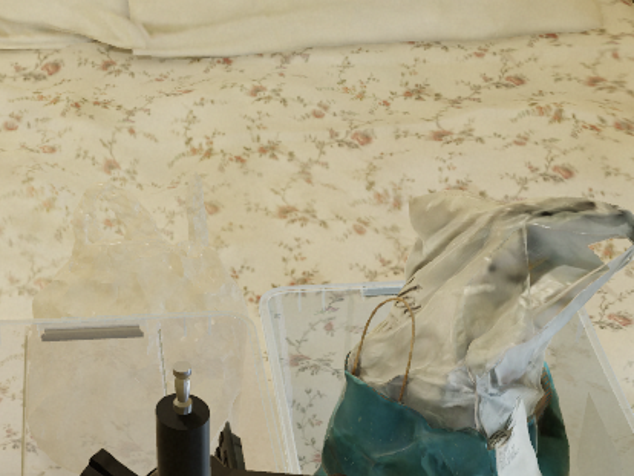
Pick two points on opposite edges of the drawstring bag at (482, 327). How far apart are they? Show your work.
Actual size ≈ 29.3 cm
Edges: (444, 428), (533, 197)
Size in the image = sqrt((533 - 444)^2 + (428 - 197)^2) = 248 px
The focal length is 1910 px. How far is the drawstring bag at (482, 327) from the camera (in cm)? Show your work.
Depth = focal length * actual size / size in the image = 1910 * 29.3 / 248 = 225.7 cm
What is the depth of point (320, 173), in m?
3.04
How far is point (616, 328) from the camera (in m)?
2.67
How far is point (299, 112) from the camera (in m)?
3.16
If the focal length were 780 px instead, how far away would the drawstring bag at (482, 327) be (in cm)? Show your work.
Depth = focal length * actual size / size in the image = 780 * 29.3 / 248 = 92.2 cm
